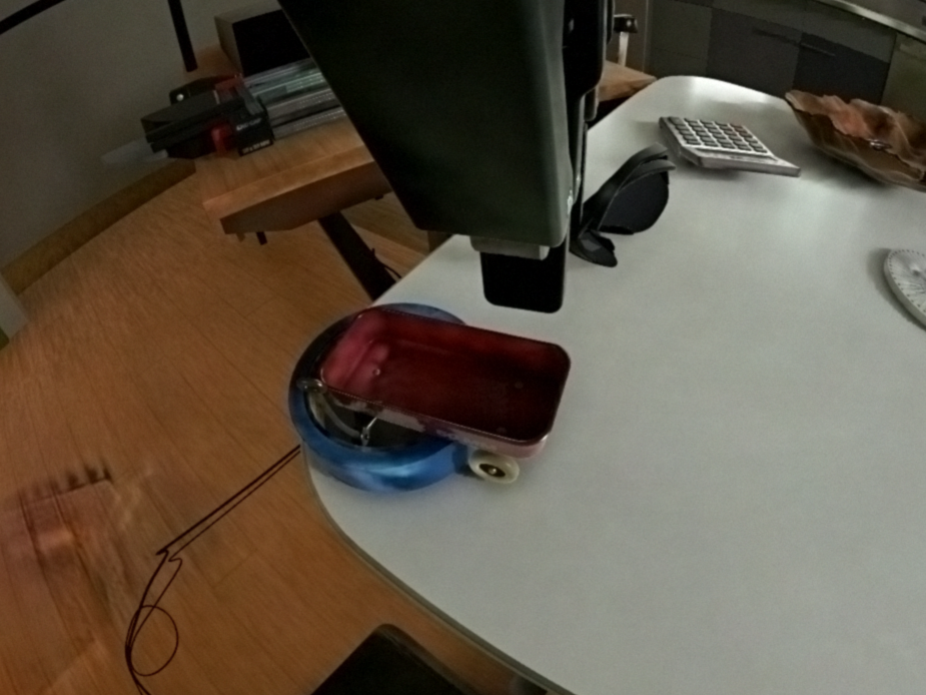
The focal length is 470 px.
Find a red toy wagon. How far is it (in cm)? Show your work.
Location: (445, 398)
Edges: (324, 359), (554, 420)
Span in the image = sqrt((554 - 324)^2 + (420 - 359)^2) = 238 px
Real span ≈ 10.1 cm
Distance = focal length * real span / span in the image = 470 * 10.1 / 238 = 19.9 cm
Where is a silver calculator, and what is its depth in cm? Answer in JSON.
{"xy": [720, 154], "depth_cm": 35.2}
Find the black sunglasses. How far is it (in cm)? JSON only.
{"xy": [619, 202], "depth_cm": 32.9}
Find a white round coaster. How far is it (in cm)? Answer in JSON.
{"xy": [921, 291], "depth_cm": 23.8}
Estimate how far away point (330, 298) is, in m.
1.390
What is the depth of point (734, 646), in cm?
13.0
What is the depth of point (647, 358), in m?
0.237
